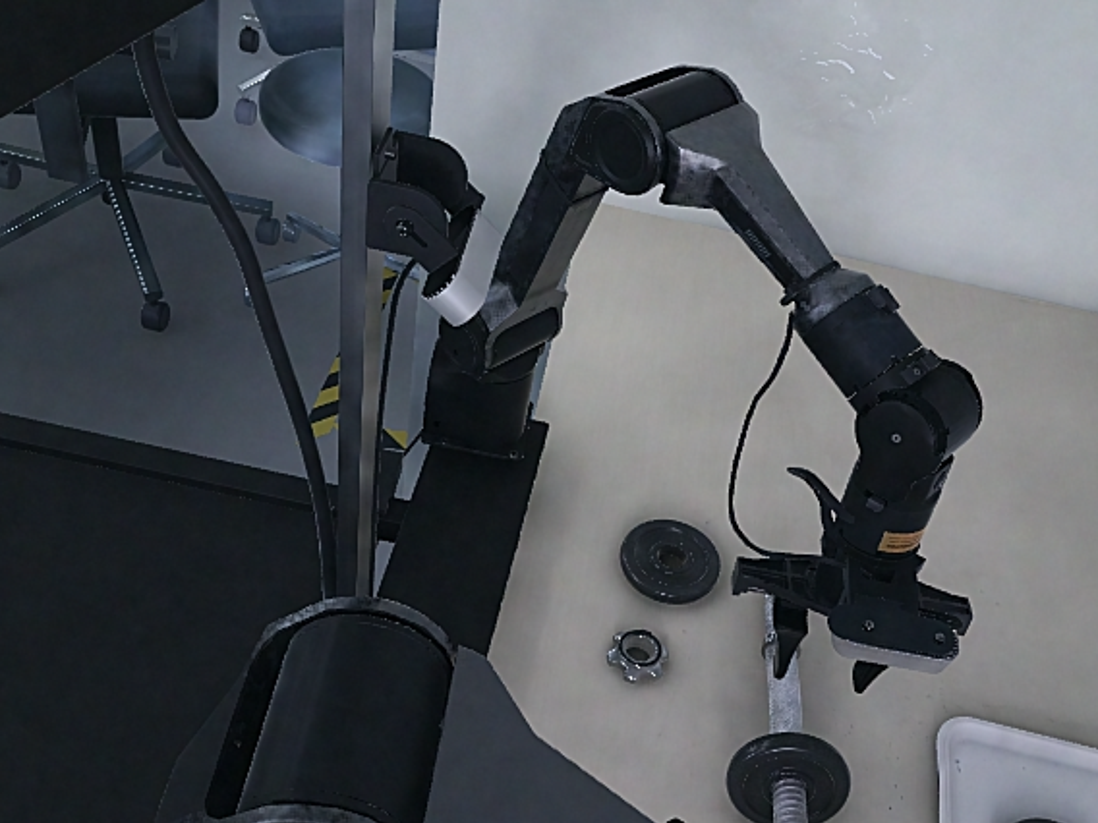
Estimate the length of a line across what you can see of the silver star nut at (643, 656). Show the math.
True size ≈ 5.3 cm
Endpoints: (606, 656), (668, 656)
Size in the image = 668 - 606 = 62 px
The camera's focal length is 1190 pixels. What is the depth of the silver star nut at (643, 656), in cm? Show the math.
Distance = focal length · true size / size in the image = 1190 · 5.3 / 62 = 101.7 cm
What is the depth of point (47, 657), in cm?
92.4
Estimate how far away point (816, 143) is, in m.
1.387
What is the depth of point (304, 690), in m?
0.397
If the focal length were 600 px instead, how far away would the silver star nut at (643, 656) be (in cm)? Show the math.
Distance = focal length · true size / size in the image = 600 · 5.3 / 62 = 51.3 cm
